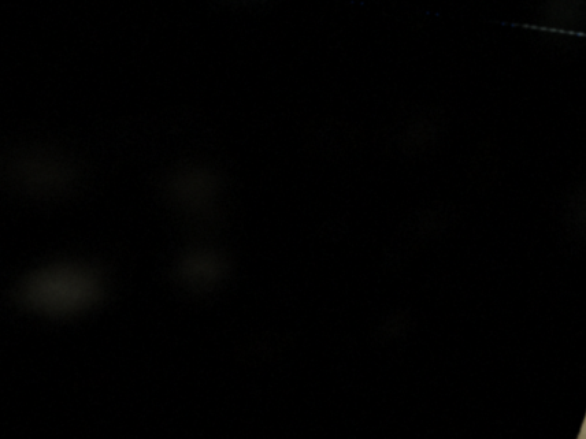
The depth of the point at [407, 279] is 861 mm.
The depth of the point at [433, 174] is 770 mm.
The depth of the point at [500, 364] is 1088 mm.
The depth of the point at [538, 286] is 1005 mm.
